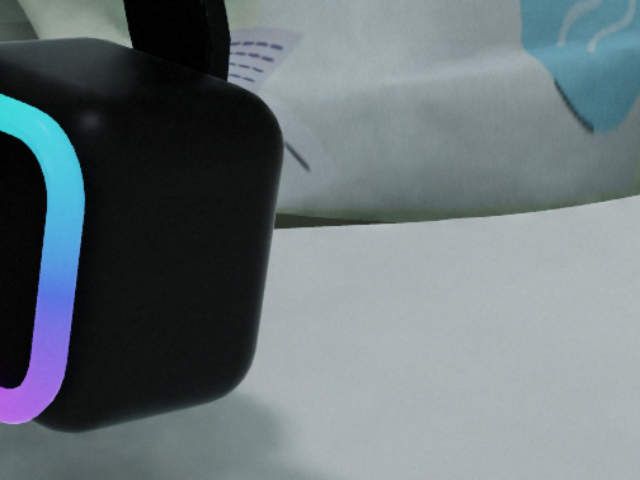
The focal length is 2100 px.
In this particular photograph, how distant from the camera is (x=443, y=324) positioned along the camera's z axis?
64.9 cm

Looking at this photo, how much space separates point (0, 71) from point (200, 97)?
4.6 centimetres

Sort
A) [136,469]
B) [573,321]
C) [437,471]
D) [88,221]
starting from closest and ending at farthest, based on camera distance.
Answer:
[88,221]
[136,469]
[437,471]
[573,321]

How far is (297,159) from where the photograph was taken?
0.753 metres

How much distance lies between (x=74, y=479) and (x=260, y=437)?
64 millimetres

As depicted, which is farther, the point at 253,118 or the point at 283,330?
the point at 283,330

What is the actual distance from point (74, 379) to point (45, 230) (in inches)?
1.40

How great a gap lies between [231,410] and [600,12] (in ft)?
0.945

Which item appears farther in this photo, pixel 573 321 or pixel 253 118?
pixel 573 321

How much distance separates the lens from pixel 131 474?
0.526m

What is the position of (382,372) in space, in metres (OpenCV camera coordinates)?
(0.018, 0.039, 0.618)

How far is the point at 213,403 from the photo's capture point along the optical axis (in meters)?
0.580

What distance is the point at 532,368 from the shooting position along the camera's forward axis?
24.85 inches

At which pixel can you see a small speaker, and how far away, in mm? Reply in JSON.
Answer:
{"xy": [46, 332], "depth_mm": 456}

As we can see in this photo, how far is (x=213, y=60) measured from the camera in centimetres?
51.8

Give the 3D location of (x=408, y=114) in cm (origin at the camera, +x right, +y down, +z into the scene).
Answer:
(3.1, -4.5, 75.2)

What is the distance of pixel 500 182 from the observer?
2.517ft

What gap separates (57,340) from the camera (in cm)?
45.7
